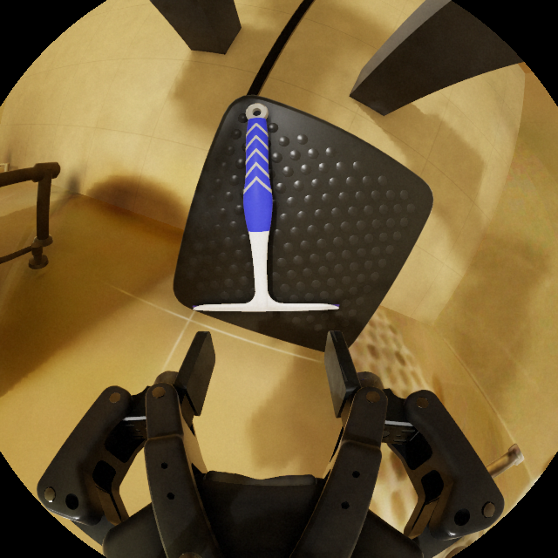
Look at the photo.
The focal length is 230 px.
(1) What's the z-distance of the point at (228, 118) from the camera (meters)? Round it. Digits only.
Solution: 0.20
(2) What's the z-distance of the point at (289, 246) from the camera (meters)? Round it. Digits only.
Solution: 0.26
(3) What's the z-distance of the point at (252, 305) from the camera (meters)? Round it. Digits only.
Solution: 0.27
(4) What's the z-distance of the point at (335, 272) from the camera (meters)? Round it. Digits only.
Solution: 0.27
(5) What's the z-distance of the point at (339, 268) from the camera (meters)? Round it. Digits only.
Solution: 0.27
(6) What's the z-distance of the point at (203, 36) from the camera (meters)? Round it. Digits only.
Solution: 0.35
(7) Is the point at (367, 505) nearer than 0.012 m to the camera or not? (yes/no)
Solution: No.
